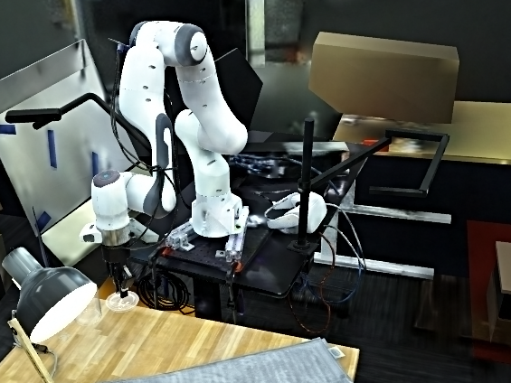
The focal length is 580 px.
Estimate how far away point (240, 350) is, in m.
1.550
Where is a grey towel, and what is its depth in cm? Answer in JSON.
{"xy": [230, 381], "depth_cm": 144.4}
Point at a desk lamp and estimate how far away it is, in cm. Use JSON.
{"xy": [42, 312], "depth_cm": 100.3}
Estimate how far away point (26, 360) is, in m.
1.568
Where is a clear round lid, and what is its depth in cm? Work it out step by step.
Position in the image: (118, 304)
Edge pixels: (105, 303), (139, 300)
Apparent size = sqrt((139 - 105)^2 + (303 - 300)^2) = 34 px
True size ≈ 9.3 cm
Depth = focal length * true size / apparent size = 580 * 9.3 / 34 = 158.6 cm
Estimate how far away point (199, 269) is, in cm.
181.8
